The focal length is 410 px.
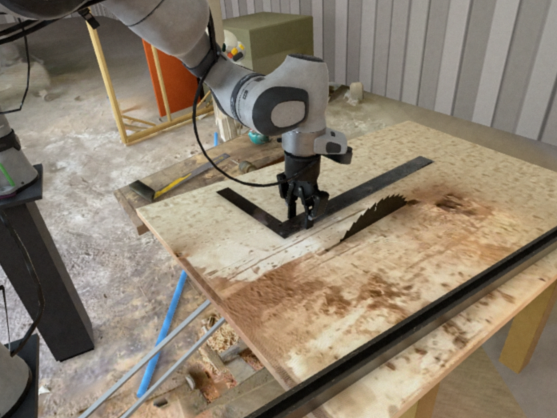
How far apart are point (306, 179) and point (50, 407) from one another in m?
1.192

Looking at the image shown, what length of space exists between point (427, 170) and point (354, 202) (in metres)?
0.294

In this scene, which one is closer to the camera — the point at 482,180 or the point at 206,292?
the point at 206,292

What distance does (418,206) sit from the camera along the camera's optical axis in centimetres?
99.0

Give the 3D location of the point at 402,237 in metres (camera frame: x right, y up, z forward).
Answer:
(0.270, -0.062, 0.885)

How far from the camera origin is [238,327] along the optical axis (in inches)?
26.70

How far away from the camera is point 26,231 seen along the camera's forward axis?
122.4 centimetres

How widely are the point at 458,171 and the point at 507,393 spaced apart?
0.741 metres

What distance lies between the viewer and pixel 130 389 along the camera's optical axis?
4.558ft

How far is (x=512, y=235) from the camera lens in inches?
34.91

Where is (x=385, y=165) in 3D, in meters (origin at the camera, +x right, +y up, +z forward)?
(0.310, 0.127, 1.183)

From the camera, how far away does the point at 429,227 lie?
3.003 feet

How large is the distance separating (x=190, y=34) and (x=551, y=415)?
1438 mm

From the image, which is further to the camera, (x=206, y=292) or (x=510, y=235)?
(x=510, y=235)

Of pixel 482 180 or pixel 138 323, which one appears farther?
pixel 138 323

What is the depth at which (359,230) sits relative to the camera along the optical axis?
90.3 centimetres

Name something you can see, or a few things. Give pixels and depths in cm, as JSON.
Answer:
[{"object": "circular saw blade", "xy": [366, 221], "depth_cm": 90.0}, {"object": "blue tube", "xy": [172, 306], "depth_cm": 165.9}]

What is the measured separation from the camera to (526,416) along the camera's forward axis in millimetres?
1217
